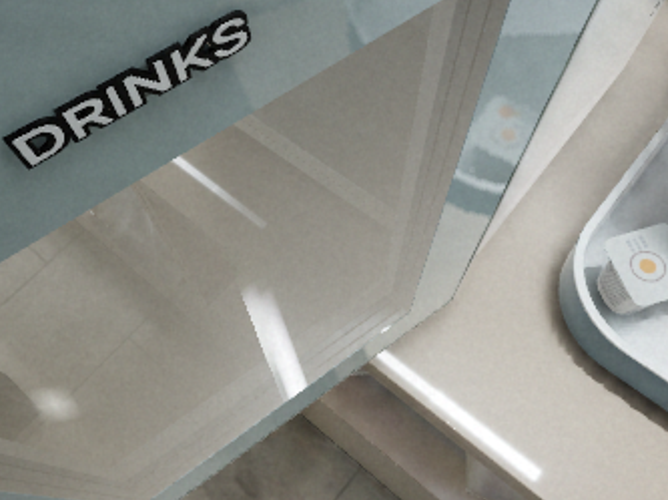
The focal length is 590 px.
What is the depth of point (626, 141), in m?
0.62
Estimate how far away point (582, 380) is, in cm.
52.2
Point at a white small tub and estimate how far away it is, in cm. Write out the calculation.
Location: (638, 262)
Edges: (632, 231), (657, 302)
Size in pixels = sqrt((657 - 632)^2 + (302 - 231)^2) = 75 px
Actual size ≈ 6.5 cm
Depth = focal length * actual size / size in pixels = 590 * 6.5 / 75 = 51.1 cm
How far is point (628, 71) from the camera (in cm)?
65.6
